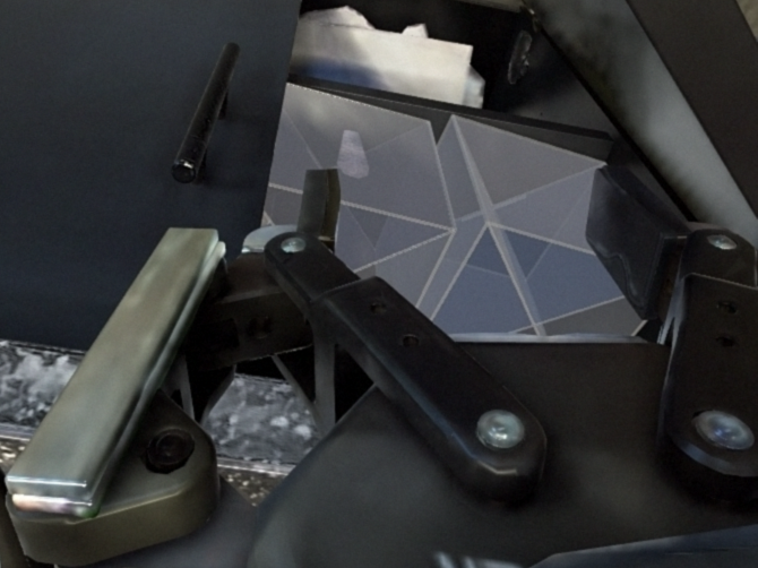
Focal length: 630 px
From the camera, how far is the spot at pixel (57, 224) (metres)? Just the number.
Answer: 0.284
Lining up with the spot at pixel (57, 224) — what's the left/right and up/down move for the gripper (metres)?
Answer: left: 0.159, then down: 0.063
How far left or right of the fingertips is the spot at pixel (36, 94) (metres)?
Answer: left: 0.214
How far do the fingertips need to slide left or right to match up with the spot at pixel (276, 386) (metres)?
Answer: left: 0.053
In the approach direction, what's the distance between the fingertips and the spot at pixel (36, 94) (metres)? Just the number.
Answer: 0.205
